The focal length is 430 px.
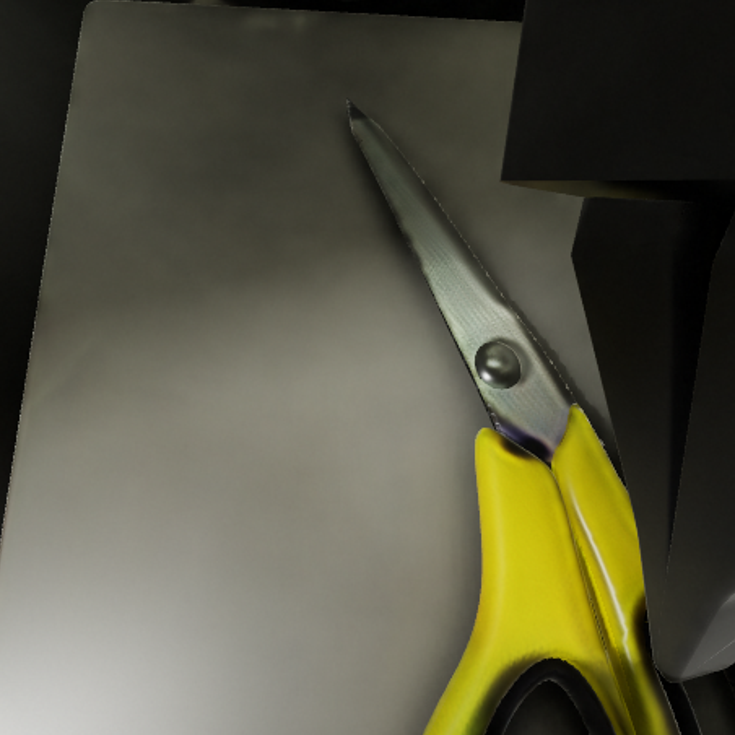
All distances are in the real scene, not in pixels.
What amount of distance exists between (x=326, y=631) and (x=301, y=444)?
0.133 ft

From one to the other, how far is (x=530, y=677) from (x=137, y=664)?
0.07m

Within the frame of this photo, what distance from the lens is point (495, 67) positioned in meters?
0.16

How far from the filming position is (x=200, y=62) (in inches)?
6.55

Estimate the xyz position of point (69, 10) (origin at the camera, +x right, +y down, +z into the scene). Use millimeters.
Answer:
(-100, -124, 217)

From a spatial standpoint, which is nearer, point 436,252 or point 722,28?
point 722,28

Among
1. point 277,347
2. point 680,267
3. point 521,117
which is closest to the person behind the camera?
point 680,267

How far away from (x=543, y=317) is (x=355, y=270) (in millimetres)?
52

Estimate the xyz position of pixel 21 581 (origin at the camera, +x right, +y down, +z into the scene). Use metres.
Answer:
(-0.064, 0.043, 0.094)

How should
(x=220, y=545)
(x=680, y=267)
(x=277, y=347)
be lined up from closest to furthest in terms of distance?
(x=680, y=267), (x=220, y=545), (x=277, y=347)

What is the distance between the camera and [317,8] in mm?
217

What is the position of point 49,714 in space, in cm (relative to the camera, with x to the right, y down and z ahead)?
(-5.5, 6.4, 8.2)

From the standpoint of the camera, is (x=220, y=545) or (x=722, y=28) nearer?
(x=722, y=28)

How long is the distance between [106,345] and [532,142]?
0.335ft

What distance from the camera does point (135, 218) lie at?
0.451 ft

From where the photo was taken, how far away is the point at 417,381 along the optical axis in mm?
108

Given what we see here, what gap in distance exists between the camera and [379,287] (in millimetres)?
122

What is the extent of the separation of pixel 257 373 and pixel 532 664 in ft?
0.29

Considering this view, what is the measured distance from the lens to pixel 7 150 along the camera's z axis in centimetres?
18.3

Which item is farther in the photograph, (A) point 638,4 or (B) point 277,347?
(B) point 277,347

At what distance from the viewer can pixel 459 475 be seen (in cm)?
9.5

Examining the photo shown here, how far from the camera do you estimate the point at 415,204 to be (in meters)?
0.13

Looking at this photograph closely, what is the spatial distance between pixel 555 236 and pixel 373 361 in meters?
0.07
